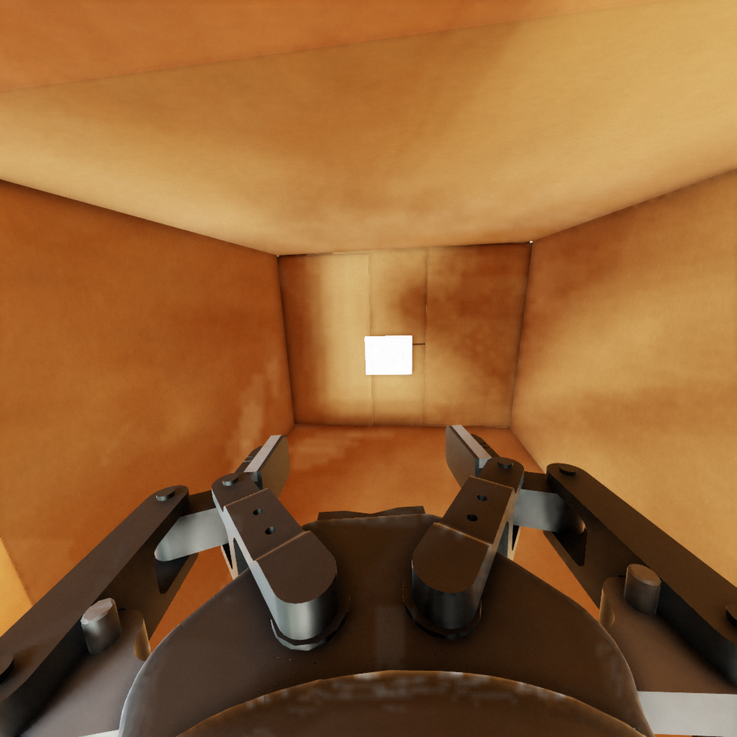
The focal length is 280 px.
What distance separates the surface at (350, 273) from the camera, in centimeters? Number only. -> 38.7
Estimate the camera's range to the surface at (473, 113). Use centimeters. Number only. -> 8.7
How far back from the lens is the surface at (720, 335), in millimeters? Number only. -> 145
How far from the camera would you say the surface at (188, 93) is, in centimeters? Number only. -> 7.4
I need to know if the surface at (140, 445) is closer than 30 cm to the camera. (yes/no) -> yes
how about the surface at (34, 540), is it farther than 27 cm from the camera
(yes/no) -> no
